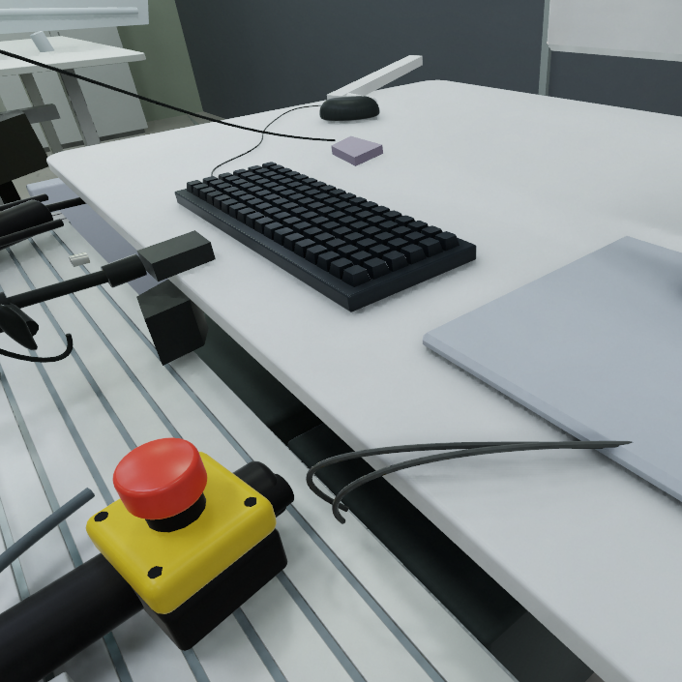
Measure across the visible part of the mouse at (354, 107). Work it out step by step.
Real size ≈ 10.1 cm
Opposite edges: (319, 110), (379, 106)
Size in the image = √((379 - 319)² + (110 - 106)²) = 60 px
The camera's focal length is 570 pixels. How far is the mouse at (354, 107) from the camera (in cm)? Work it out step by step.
Distance = focal length × real size / size in the image = 570 × 10.1 / 60 = 96.0 cm
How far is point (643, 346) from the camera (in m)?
0.362
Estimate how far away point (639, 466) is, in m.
0.283
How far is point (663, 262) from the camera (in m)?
0.457
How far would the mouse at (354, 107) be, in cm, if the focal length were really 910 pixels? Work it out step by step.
Distance = focal length × real size / size in the image = 910 × 10.1 / 60 = 153.2 cm
